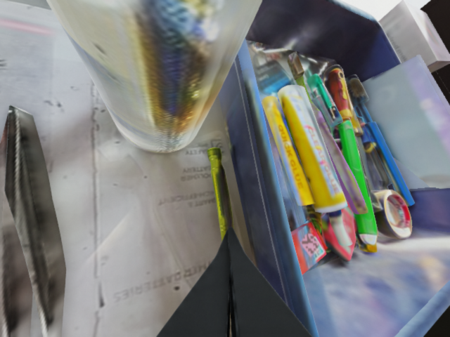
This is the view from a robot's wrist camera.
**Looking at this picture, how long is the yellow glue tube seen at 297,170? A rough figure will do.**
~0.11 m

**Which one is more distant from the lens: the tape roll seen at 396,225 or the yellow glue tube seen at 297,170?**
The tape roll

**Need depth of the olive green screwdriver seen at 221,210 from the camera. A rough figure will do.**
~0.11 m

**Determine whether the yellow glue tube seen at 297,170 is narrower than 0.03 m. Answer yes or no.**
Yes

